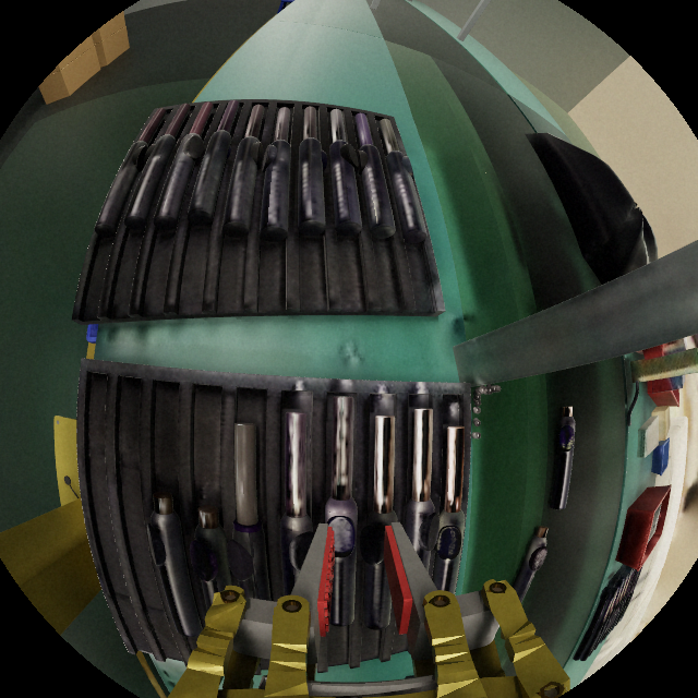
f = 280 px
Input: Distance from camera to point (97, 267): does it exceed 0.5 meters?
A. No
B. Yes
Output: A
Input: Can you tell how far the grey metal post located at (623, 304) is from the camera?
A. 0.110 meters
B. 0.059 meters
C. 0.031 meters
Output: A
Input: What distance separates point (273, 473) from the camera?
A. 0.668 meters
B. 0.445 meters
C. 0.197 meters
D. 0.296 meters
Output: C
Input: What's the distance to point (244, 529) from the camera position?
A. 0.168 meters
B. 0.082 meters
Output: A
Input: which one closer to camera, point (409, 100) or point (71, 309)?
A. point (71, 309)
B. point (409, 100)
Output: B
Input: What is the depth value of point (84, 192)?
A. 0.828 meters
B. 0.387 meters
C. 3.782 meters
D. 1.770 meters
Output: A
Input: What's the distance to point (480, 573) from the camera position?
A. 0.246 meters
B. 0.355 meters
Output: A
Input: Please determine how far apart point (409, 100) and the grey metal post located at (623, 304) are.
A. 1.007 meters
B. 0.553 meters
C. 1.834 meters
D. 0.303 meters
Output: B
